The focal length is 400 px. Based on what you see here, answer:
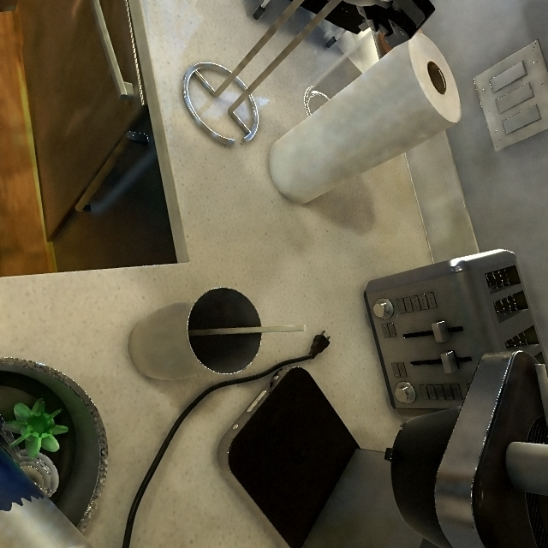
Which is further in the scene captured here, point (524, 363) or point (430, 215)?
point (430, 215)

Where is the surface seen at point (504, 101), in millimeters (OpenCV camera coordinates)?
(465, -348, 806)

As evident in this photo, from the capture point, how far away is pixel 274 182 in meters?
0.68

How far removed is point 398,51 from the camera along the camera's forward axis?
0.48 m

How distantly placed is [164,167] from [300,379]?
36.3 cm

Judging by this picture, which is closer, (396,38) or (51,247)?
(396,38)

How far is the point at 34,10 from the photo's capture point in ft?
3.56

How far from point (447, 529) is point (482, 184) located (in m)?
0.77

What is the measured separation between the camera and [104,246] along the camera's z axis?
846 mm

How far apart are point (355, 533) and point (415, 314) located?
0.34 meters

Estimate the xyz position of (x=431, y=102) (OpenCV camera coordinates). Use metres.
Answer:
(0.188, -0.205, 0.477)

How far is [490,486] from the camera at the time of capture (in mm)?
259

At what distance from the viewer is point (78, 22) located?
0.82 metres

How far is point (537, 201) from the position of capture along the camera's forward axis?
30.85 inches

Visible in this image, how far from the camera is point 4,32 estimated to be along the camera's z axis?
1345 mm

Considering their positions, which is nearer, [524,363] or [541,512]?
[541,512]

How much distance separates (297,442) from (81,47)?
2.816 ft
